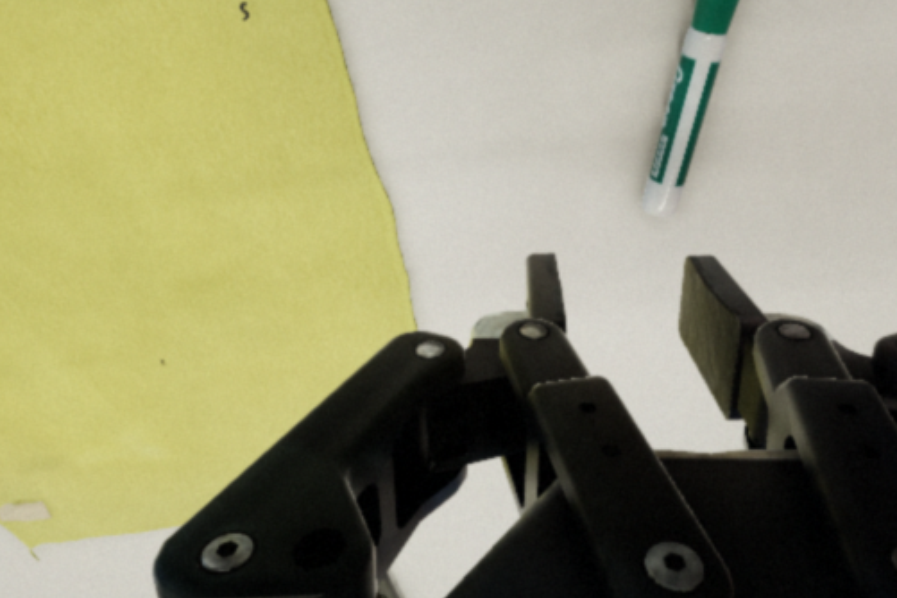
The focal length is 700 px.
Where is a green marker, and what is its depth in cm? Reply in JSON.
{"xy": [695, 70], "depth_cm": 30.8}
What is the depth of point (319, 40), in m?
0.311
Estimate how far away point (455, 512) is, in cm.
48.5
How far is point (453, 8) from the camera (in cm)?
30.9
